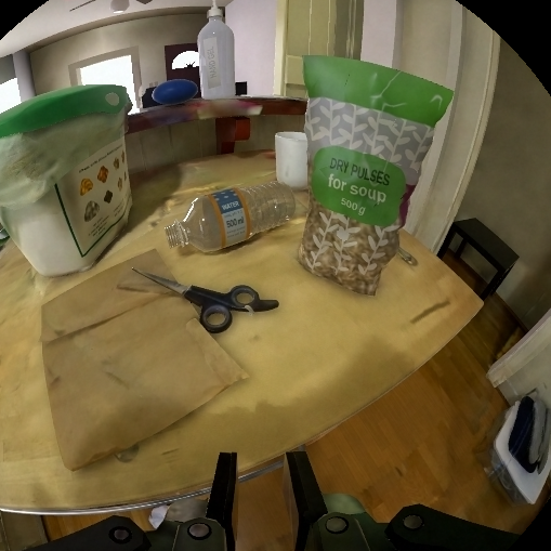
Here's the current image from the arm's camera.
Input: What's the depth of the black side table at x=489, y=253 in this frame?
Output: 1273 millimeters
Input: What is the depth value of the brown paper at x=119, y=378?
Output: 161 millimeters
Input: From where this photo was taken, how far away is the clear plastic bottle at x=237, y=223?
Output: 262 millimeters
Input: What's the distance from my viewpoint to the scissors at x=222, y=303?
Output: 223 millimeters
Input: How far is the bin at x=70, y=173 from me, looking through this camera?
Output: 183 millimeters
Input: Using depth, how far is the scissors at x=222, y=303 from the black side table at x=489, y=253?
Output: 1876 millimeters
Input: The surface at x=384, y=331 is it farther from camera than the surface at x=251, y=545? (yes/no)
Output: No
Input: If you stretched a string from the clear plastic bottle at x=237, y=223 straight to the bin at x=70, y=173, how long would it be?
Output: 197 millimeters
